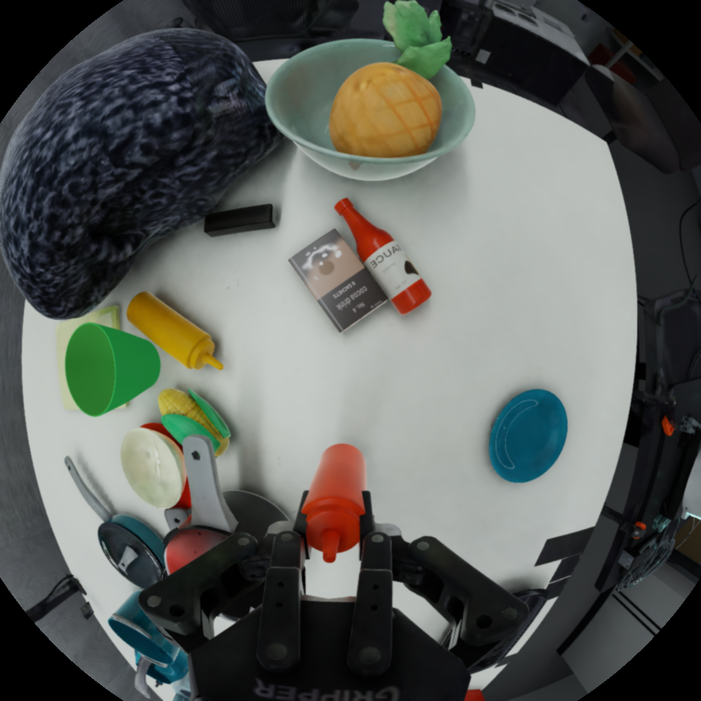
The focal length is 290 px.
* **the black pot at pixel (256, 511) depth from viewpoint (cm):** 21
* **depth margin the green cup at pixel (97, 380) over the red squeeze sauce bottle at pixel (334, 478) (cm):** 5
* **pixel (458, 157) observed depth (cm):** 24
